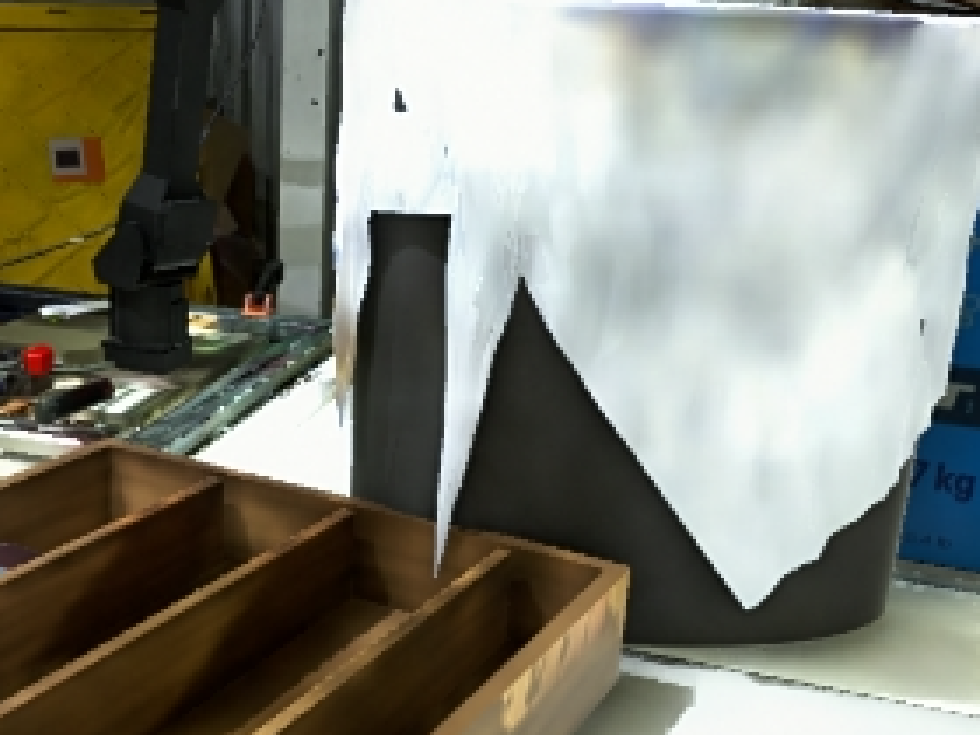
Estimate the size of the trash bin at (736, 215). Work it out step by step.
Real span: about 26.9 cm
Opposite edges: (637, 647), (679, 0)
Apparent span = sqrt((679 - 637)^2 + (647 - 0)^2) = 648 px
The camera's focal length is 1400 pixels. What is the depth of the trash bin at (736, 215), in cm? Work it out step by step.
Depth = focal length * real span / apparent span = 1400 * 26.9 / 648 = 58.1 cm
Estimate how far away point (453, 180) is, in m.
0.559
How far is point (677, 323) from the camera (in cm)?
55.2
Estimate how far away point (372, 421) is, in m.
0.616
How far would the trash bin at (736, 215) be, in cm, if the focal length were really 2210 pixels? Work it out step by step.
Depth = focal length * real span / apparent span = 2210 * 26.9 / 648 = 91.7 cm
